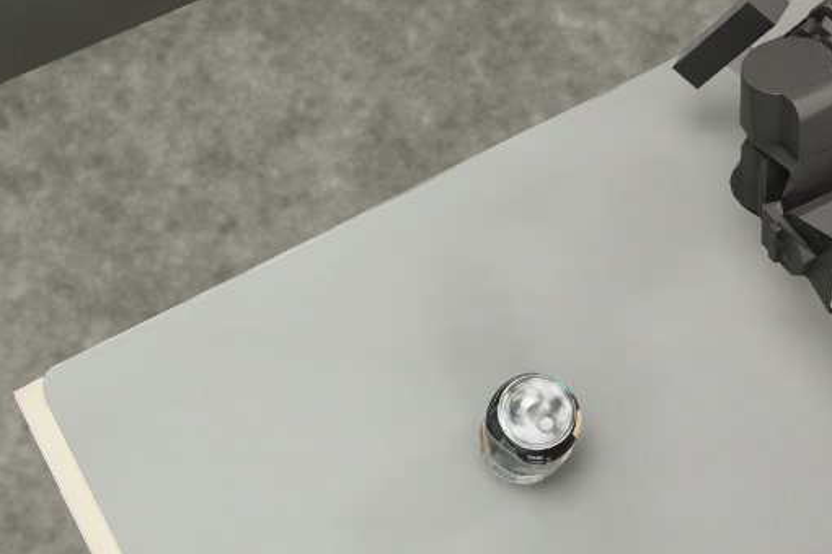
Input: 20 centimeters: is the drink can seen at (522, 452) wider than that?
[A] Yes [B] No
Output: [B]
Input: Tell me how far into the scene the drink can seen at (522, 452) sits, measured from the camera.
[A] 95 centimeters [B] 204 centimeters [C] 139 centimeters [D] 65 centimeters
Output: [A]
